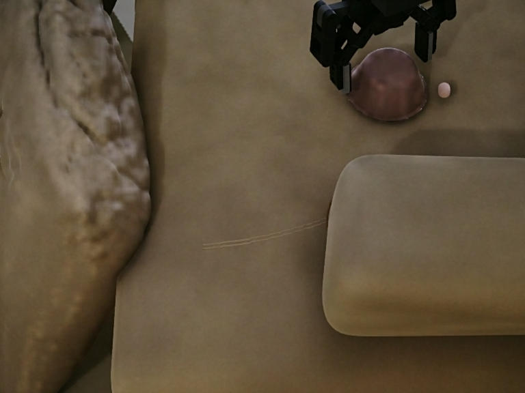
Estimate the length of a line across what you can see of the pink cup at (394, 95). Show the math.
Actual size ≈ 7.5 cm
Edge pixels: (362, 60), (413, 115)
Size in pixels = √((413 - 362)² + (115 - 60)²) = 75 px
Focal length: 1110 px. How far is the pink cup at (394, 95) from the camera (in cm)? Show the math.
Distance = focal length · actual size / size in pixels = 1110 · 7.5 / 75 = 111.0 cm
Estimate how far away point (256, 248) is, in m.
1.030
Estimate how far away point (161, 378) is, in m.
0.978
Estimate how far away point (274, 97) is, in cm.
112.5
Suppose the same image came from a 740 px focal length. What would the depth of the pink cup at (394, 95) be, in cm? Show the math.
Distance = focal length · actual size / size in pixels = 740 · 7.5 / 75 = 74.0 cm
